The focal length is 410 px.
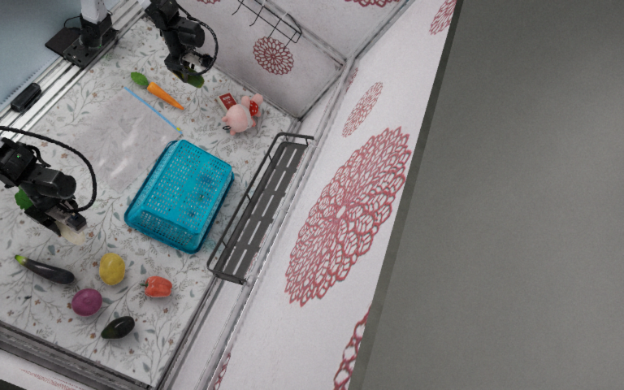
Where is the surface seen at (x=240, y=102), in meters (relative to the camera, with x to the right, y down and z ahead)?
(-0.290, -0.372, 1.666)

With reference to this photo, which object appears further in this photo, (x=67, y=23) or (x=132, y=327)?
(x=67, y=23)

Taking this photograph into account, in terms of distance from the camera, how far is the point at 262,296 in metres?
0.923

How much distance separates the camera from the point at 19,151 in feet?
2.982

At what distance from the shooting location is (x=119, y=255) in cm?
123.2

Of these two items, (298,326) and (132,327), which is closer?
(298,326)

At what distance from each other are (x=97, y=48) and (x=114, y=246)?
694 millimetres

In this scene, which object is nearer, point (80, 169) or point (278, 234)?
point (278, 234)

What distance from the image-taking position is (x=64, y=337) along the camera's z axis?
1.124 metres

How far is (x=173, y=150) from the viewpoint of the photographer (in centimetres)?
135.0

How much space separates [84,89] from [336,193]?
1.031 meters

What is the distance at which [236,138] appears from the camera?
5.244 feet

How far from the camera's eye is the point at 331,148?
1.117 meters

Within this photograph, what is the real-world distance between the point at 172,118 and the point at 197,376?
2.931 ft

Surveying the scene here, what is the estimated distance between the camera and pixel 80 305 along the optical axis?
1122mm

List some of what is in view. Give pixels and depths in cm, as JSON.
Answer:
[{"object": "black block", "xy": [24, 99], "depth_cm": 125.9}, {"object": "yellow potato", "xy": [110, 272], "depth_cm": 118.4}, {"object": "pink plush toy", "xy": [243, 115], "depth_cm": 154.0}, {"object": "dark purple eggplant", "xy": [53, 275], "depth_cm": 112.8}, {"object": "dark green avocado", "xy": [119, 330], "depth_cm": 114.1}, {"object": "purple onion", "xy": [91, 299], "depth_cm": 113.4}]

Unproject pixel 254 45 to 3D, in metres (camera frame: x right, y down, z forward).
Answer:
(-0.223, -0.581, 1.608)

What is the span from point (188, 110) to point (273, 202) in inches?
24.87
